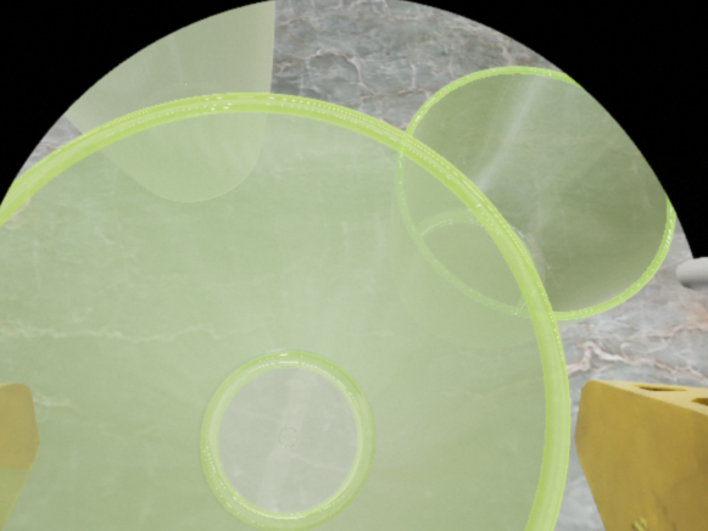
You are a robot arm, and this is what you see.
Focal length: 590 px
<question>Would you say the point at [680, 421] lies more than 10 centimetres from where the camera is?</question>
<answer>nope</answer>
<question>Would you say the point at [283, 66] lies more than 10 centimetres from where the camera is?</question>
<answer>yep</answer>
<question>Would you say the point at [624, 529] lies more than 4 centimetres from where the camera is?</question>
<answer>yep</answer>
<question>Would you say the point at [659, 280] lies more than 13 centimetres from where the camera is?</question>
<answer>yep</answer>
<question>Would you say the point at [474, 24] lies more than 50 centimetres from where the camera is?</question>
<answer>nope</answer>
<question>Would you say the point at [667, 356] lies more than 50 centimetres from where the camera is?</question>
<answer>nope</answer>
